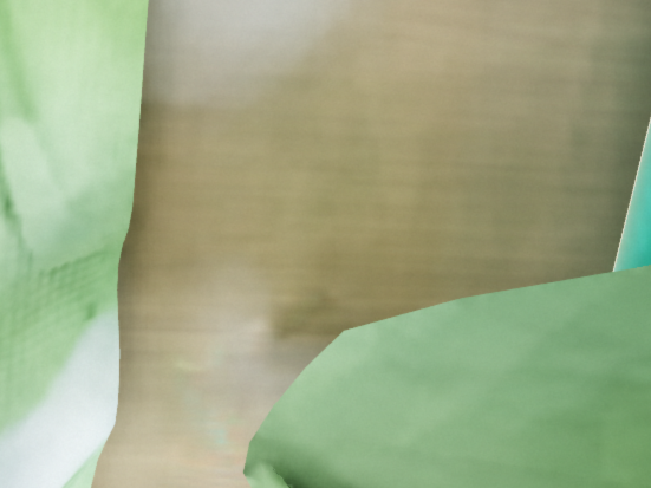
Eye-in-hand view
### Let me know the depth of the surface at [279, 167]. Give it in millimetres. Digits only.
183

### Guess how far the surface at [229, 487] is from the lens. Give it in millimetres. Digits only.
206

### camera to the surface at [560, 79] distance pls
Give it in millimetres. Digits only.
186

